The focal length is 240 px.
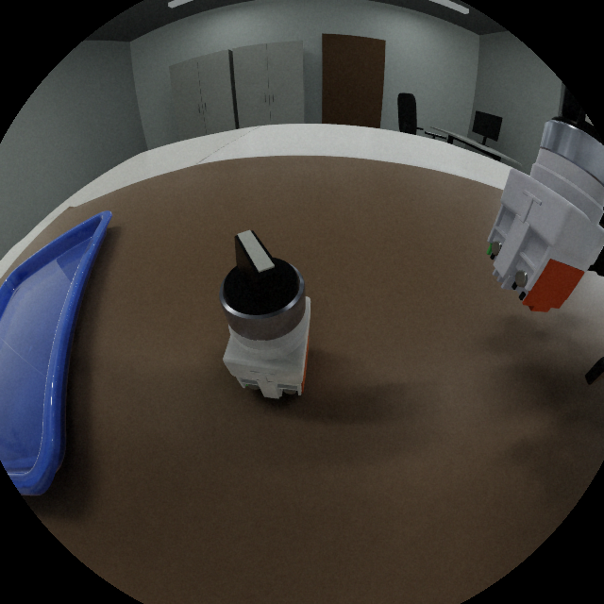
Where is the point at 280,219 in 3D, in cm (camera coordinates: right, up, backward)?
(-2.1, 8.0, -21.8)

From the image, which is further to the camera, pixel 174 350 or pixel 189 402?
pixel 174 350

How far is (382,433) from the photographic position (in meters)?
0.09

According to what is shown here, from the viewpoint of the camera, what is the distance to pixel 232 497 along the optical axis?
0.239 ft

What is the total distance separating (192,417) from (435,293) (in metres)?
0.17

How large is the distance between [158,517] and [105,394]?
0.260ft

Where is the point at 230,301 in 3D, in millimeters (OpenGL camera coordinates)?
(-20, 0, -65)

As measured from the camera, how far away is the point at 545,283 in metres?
0.04

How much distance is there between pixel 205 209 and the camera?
24.6 centimetres

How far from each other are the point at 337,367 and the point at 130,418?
0.385 ft

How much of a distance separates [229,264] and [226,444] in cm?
12.7

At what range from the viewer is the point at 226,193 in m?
0.27

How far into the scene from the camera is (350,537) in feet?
0.20

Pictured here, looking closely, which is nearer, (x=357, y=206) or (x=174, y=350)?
(x=174, y=350)

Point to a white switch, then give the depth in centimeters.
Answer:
[551,250], 3.6 centimeters

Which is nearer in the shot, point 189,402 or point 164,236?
point 189,402

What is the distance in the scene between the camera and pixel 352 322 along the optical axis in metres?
0.14

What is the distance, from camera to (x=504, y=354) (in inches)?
4.44
